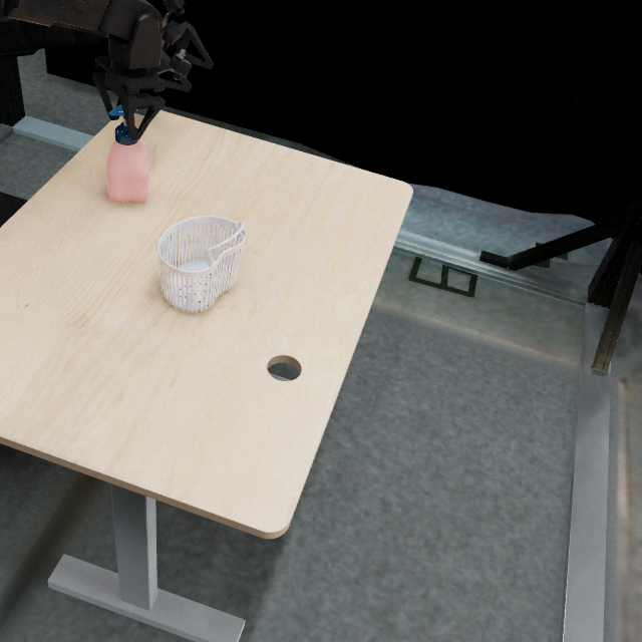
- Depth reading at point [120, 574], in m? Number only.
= 1.33
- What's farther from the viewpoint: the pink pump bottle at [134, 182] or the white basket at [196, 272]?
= pink pump bottle
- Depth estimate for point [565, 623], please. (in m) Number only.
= 1.52
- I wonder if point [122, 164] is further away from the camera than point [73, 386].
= yes
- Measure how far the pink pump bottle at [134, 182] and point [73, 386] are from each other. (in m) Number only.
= 0.41
